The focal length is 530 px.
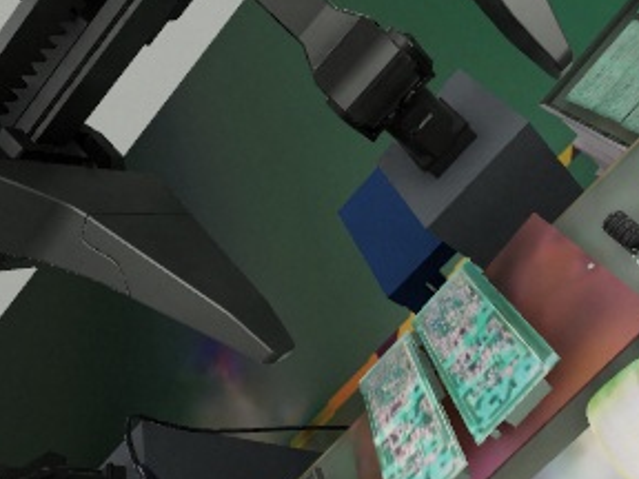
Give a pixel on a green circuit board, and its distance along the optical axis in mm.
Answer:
(482, 329), 343 mm

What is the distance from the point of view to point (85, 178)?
0.143 m

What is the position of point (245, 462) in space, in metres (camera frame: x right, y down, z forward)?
(-0.101, 0.335, 0.814)

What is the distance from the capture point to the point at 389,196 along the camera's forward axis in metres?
1.020

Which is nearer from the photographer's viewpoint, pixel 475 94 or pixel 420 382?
pixel 420 382

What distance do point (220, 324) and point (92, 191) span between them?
4.5 centimetres

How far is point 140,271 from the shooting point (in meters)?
0.127

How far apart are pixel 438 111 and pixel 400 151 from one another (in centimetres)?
10.2

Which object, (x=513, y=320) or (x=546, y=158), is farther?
(x=546, y=158)

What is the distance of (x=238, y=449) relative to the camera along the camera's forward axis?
2.715ft

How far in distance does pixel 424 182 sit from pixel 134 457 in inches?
14.11

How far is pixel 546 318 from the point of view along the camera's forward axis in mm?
328

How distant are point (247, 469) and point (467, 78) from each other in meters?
0.627

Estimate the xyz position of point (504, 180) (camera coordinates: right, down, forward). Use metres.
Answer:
(0.187, -0.059, 0.502)

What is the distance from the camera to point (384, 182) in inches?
41.23

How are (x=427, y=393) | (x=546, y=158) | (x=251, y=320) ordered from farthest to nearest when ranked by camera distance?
(x=546, y=158), (x=427, y=393), (x=251, y=320)

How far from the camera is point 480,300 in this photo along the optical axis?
0.363 m

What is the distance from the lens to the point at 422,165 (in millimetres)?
517
